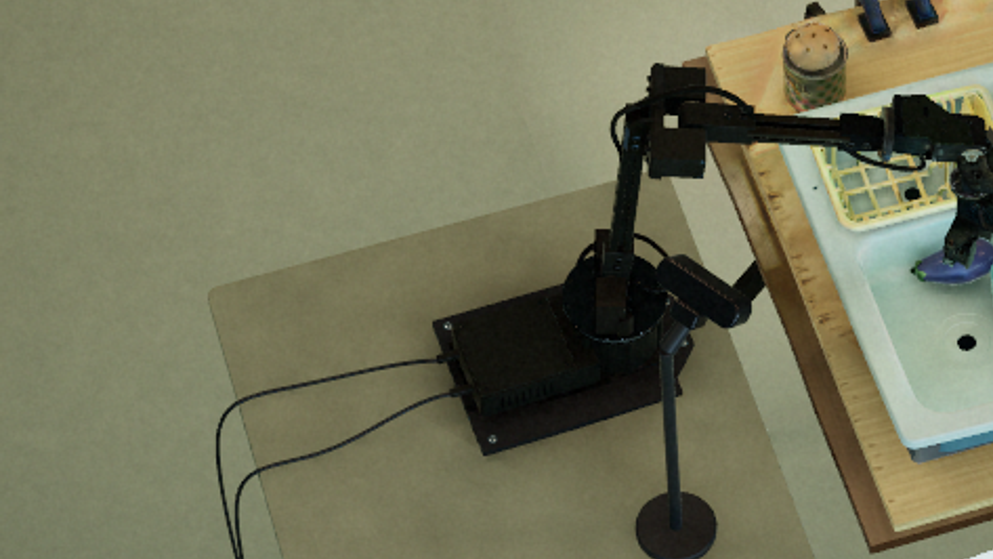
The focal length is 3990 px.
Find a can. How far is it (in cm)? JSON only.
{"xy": [805, 97], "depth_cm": 393.5}
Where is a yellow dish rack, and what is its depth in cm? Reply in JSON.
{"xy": [851, 219], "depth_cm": 383.4}
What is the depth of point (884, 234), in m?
3.77
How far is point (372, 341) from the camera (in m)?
3.84
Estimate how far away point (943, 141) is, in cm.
353.1
